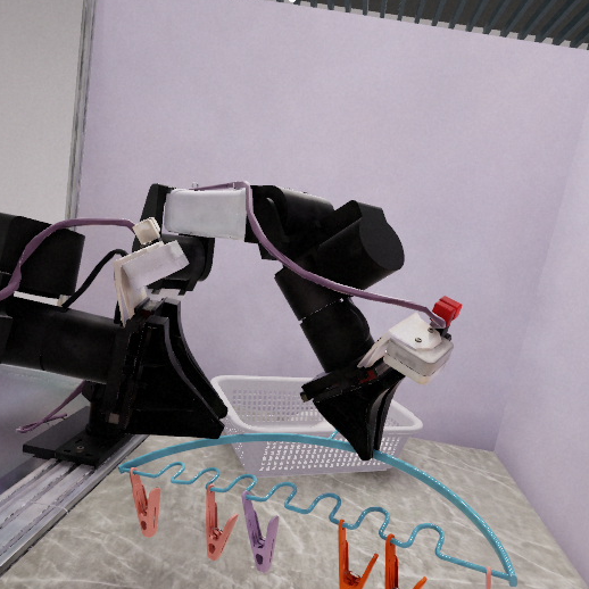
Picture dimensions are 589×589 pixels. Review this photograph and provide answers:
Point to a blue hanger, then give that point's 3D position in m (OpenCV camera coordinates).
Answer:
[263,563], at (-0.029, 0.253, 0.439)

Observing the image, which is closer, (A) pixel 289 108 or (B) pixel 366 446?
(B) pixel 366 446

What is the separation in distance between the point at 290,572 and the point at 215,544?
0.508 feet

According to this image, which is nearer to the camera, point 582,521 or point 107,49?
point 582,521

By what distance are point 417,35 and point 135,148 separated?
2.101 ft

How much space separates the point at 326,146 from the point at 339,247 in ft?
2.269

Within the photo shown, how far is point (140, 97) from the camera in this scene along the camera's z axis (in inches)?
42.43

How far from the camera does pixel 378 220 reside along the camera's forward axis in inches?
16.38

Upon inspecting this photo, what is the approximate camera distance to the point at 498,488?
870mm

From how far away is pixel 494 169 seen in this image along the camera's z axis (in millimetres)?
1005

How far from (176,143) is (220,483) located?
28.28 inches

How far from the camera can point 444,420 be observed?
1.055 meters

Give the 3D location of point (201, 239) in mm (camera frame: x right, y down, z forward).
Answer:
(-130, -77, 691)

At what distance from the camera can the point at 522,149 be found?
996 mm

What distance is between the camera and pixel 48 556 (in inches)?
21.42

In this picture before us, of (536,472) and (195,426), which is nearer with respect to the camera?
(195,426)

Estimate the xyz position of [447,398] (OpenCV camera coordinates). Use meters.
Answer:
(0.344, 0.234, 1.051)

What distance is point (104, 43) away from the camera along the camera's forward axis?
107.9 centimetres
